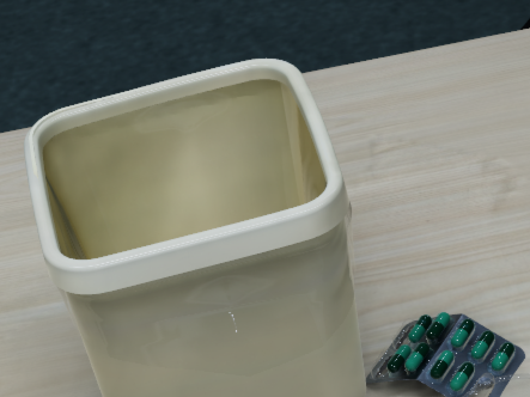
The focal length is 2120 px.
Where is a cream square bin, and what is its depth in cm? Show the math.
Position in the image: (174, 396)
Endpoints: (97, 382), (356, 308)
Apparent size = √((356 − 97)² + (382 − 308)²) = 269 px
Actual size ≈ 14.4 cm
Distance = focal length × actual size ÷ apparent size = 2120 × 14.4 ÷ 269 = 113.5 cm
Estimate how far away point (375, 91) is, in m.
1.408
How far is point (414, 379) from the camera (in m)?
1.192
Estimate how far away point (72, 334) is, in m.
1.263
